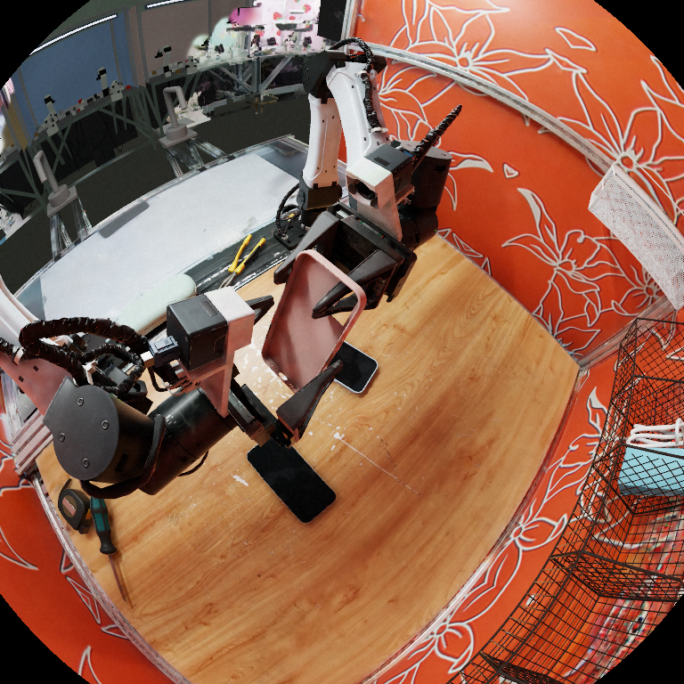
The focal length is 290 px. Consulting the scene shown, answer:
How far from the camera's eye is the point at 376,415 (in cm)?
49.0

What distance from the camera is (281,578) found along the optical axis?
343mm

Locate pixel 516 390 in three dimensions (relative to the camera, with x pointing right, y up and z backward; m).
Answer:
(0.375, -0.105, -0.548)

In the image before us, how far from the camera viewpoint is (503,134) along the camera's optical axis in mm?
468

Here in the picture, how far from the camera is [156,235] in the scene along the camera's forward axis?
621 millimetres

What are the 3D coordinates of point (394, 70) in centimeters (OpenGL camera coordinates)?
(13.7, 70.0, -51.6)

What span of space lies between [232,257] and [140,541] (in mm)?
600

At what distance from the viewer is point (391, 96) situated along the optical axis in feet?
1.913

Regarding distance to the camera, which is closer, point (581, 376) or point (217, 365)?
point (217, 365)

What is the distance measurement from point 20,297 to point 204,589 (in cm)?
91.6

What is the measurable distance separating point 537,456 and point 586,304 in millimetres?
401

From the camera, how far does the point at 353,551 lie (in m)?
0.378

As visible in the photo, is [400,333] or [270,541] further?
[400,333]

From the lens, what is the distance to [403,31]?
16.15 inches

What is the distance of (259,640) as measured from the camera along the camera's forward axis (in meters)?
0.278

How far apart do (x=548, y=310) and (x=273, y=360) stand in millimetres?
730

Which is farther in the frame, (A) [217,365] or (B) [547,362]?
(B) [547,362]
